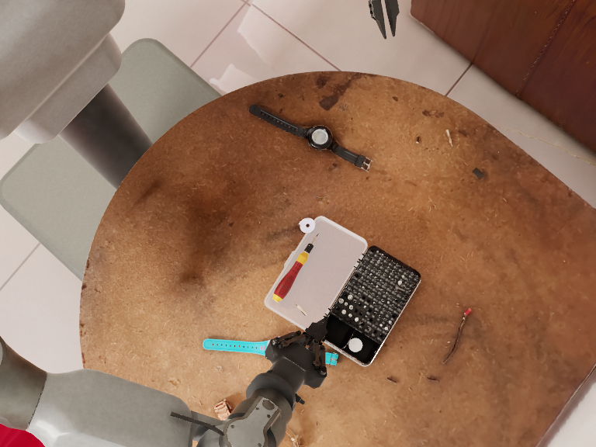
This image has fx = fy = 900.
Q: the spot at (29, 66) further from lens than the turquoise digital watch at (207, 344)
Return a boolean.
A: false
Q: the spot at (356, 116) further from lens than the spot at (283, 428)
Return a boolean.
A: true
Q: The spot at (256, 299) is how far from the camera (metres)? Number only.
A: 1.4
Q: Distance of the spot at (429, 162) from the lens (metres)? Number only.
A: 1.4
